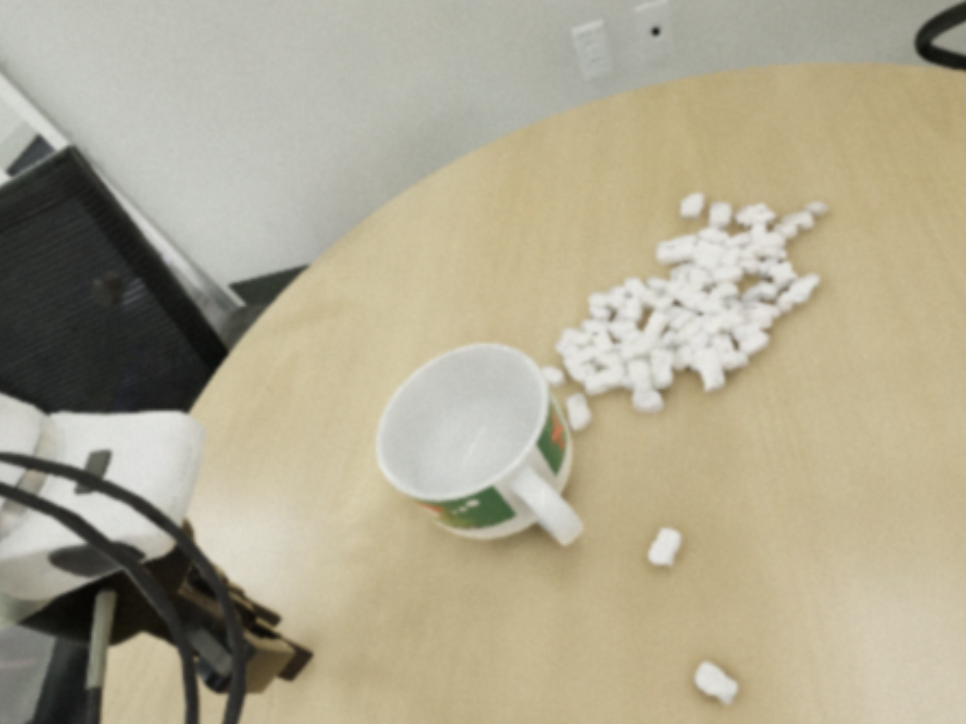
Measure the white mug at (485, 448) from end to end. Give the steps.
Real size ≈ 12.4 cm
Edges: (378, 463), (569, 438)
Size in the image = √((569 − 378)² + (463 − 438)²) = 193 px
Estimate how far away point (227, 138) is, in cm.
163.7
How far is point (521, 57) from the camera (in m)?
1.45
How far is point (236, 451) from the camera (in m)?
0.60
